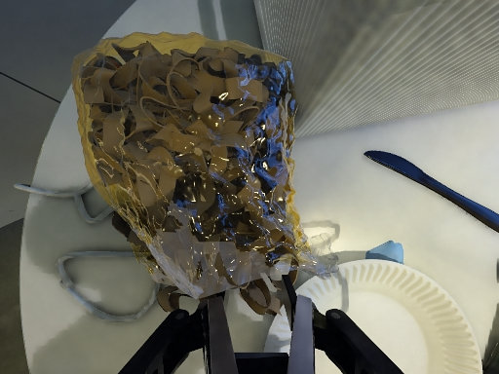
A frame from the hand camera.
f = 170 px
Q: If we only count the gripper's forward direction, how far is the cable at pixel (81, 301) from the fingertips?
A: 2.1 centimeters
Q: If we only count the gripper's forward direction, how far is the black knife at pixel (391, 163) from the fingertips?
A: 4.5 centimeters
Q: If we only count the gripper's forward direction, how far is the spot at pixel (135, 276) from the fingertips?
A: 3.0 centimeters
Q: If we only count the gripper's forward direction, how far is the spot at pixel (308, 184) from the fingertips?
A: 4.5 centimeters
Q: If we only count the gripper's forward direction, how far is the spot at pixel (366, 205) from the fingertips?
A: 4.1 centimeters
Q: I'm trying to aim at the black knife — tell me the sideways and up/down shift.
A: right: 16.4 centimeters and up: 11.9 centimeters
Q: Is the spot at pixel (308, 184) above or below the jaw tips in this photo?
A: above
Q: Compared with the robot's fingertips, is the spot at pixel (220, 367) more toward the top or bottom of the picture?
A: bottom
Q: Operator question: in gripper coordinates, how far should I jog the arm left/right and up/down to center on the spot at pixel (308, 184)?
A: right: 6.5 centimeters and up: 9.4 centimeters
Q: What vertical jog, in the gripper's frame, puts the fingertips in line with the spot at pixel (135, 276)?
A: down: 1.2 centimeters
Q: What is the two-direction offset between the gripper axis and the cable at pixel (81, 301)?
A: left: 19.3 centimeters and down: 3.6 centimeters
